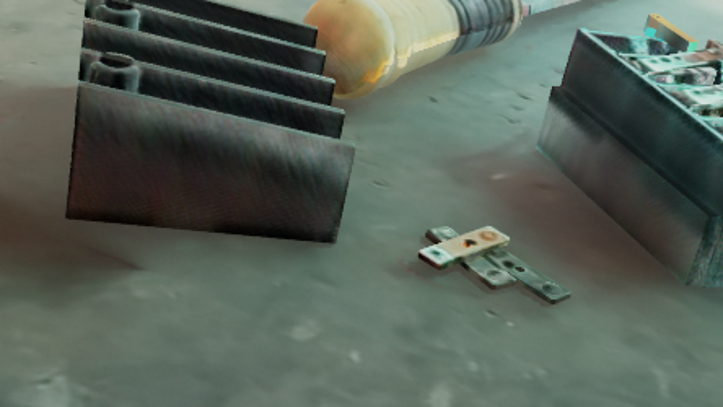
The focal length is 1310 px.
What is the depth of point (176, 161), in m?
0.328
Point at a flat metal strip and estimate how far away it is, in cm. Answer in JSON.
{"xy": [546, 285], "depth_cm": 34.2}
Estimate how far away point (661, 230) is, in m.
0.368
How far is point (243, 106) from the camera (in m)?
0.345
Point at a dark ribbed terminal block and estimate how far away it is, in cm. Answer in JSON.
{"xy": [214, 106], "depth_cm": 34.4}
